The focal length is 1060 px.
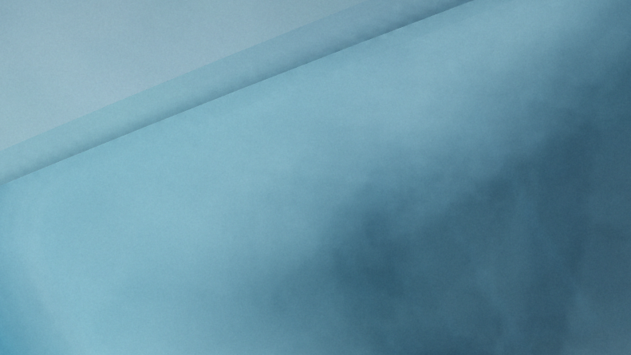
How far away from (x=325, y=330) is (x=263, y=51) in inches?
3.59

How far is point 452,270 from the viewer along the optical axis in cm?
17.6

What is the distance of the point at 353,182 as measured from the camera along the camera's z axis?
6.84 inches

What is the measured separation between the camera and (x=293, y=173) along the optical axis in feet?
0.577

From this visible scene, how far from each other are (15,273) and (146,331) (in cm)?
2.6

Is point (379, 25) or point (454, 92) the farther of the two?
point (454, 92)

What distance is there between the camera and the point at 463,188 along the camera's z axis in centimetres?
16.9

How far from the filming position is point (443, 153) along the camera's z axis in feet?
0.550

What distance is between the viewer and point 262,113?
173 mm

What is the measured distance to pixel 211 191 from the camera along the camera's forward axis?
18.2 cm

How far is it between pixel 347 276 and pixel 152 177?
3.8cm

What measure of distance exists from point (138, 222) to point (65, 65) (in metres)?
0.078

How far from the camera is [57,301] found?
0.654ft

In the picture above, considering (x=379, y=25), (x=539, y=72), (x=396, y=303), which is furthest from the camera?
(x=396, y=303)

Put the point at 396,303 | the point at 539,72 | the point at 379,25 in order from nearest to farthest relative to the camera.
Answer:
the point at 379,25
the point at 539,72
the point at 396,303

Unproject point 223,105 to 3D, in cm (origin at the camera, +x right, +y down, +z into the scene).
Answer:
(-1.5, -1.2, 17.4)

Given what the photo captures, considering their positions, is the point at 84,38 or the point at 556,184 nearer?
the point at 84,38

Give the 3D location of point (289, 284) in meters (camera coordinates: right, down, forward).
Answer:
(-0.005, 0.019, 0.185)

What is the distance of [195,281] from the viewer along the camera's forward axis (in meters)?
0.190

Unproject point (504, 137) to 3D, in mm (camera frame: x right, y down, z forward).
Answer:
(29, -6, 164)

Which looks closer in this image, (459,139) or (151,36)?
(151,36)

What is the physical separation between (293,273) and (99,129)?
76 mm

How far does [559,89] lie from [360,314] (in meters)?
0.053
